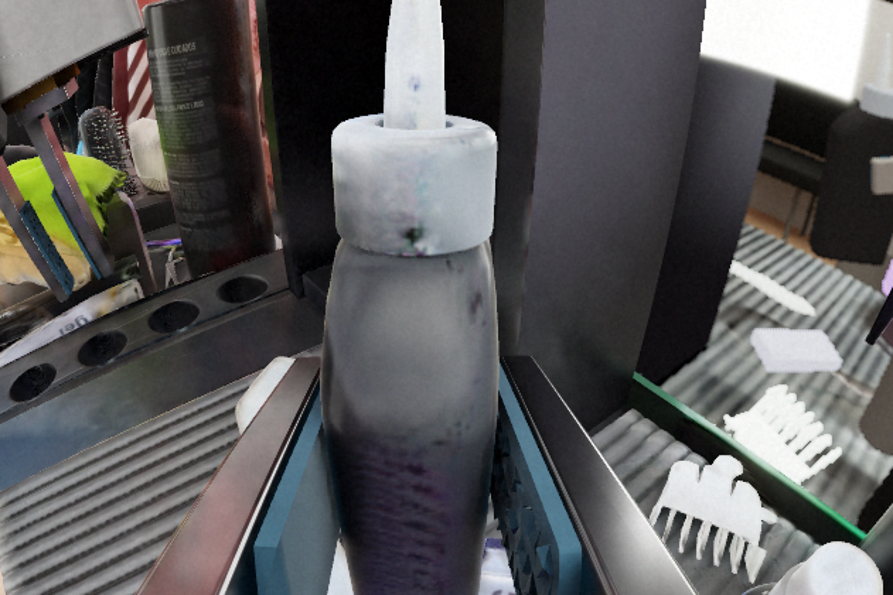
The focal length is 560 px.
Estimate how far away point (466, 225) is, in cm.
6.7
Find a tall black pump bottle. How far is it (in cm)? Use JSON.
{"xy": [197, 153], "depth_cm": 35.6}
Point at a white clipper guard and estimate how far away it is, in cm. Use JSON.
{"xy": [715, 488], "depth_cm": 21.5}
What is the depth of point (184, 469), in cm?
23.5
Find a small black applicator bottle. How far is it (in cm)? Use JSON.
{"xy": [406, 447], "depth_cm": 6.2}
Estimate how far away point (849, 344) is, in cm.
16.3
